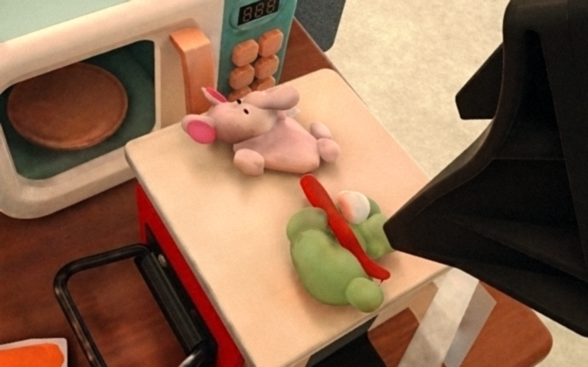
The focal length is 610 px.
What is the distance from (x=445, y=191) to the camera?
176 mm

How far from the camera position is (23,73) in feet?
0.995

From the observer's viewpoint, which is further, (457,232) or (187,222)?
(187,222)

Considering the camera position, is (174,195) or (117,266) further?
(117,266)

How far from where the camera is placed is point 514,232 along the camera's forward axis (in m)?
0.172

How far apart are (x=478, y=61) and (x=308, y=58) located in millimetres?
1165

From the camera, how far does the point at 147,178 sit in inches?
12.74

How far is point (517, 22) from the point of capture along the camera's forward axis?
0.373 feet

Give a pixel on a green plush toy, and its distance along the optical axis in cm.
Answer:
(331,277), 28.0 cm

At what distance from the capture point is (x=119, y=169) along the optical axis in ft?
1.362

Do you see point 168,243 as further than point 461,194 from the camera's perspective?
Yes

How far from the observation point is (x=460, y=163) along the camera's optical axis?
0.166 meters

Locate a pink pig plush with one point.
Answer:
(260, 133)

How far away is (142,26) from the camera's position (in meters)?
0.330

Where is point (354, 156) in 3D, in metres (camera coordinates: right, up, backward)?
(0.035, 0.016, -0.354)

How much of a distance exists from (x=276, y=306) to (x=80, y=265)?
129 mm

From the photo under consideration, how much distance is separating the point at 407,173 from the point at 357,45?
1.250 metres

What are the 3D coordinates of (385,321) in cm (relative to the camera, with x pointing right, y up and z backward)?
(6.2, -9.3, -41.0)

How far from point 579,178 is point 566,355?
116.4cm
